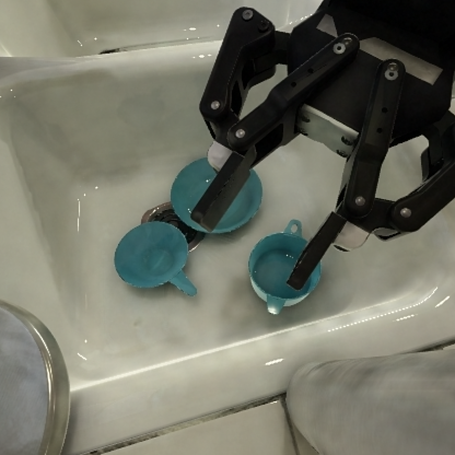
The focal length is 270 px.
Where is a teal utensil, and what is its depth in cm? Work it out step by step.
Location: (133, 261)
Opposite edges: (116, 248), (185, 260)
Size in the image = √((185 − 116)² + (260 − 248)²) = 70 px
Real size ≈ 9.9 cm
Distance = focal length × real size ÷ size in the image = 270 × 9.9 ÷ 70 = 38.2 cm
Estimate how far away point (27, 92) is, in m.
0.329
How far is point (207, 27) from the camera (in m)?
0.641
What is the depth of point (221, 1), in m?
0.616
